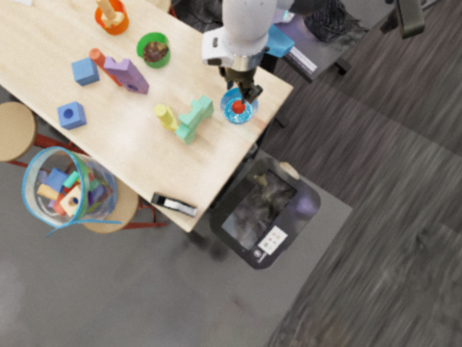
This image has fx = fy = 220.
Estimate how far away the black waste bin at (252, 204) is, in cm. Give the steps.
Physical span ≈ 47.8 cm
Edges: (234, 251), (292, 177)
Apparent span = √((292 − 234)² + (251 − 177)²) = 94 px
Depth = focal length × physical span ÷ apparent span = 220 × 47.8 ÷ 94 = 111.9 cm
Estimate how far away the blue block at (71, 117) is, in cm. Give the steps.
Physical span ≈ 8.7 cm
Edges: (68, 103), (74, 128)
Apparent span = √((74 − 68)² + (128 − 103)²) = 26 px
Depth = focal length × physical span ÷ apparent span = 220 × 8.7 ÷ 26 = 73.6 cm
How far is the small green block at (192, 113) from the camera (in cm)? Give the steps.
Physical span ≈ 7.9 cm
Edges: (182, 125), (200, 104)
Apparent span = √((200 − 182)² + (125 − 104)²) = 28 px
Depth = focal length × physical span ÷ apparent span = 220 × 7.9 ÷ 28 = 62.1 cm
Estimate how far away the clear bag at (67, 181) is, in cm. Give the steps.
Physical span ≈ 31.3 cm
Edges: (61, 147), (75, 223)
Apparent span = √((75 − 61)² + (223 − 147)²) = 77 px
Depth = focal length × physical span ÷ apparent span = 220 × 31.3 ÷ 77 = 89.4 cm
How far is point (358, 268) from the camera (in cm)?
150.9
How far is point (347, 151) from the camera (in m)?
1.630
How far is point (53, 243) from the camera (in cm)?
178.7
